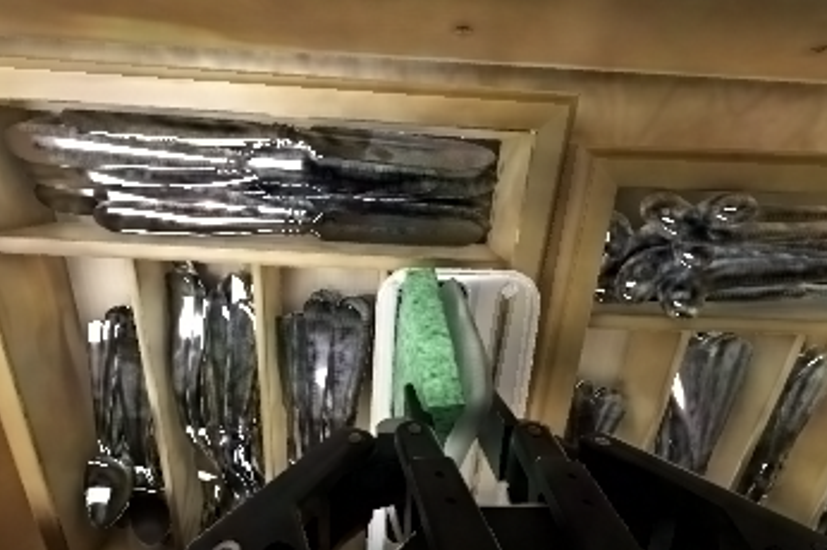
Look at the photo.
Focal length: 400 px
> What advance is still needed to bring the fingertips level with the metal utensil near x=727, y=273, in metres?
0.043 m
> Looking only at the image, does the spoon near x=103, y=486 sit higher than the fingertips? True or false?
false
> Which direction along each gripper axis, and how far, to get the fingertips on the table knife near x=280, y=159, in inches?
3.1 in to the left / 4.3 in up / 2.5 in forward
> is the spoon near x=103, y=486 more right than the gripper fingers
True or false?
false
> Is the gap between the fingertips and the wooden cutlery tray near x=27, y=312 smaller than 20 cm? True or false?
false
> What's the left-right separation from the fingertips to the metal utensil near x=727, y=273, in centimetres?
15.2 cm to the right
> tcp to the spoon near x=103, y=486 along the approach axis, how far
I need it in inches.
3.6 in
